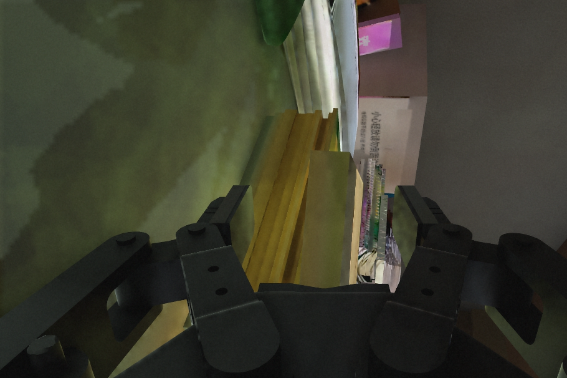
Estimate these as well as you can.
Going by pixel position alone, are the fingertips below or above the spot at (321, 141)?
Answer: below
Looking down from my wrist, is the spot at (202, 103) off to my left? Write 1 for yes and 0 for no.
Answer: 1
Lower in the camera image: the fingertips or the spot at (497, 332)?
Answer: the spot at (497, 332)
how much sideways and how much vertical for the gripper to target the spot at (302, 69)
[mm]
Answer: 19 to the left, then 38 up
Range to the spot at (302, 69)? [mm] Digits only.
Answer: 355
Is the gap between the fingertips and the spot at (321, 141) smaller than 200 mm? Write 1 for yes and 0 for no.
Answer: 1
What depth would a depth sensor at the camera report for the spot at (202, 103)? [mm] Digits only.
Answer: 186
